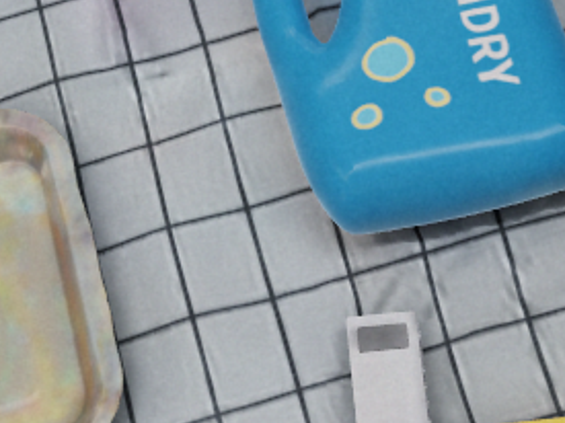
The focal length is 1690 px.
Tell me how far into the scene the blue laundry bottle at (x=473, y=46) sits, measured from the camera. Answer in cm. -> 74.9 cm
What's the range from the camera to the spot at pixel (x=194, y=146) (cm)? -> 81.4 cm
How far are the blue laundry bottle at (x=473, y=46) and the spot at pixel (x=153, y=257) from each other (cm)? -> 17.9 cm
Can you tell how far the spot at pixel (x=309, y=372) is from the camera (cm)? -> 75.9 cm
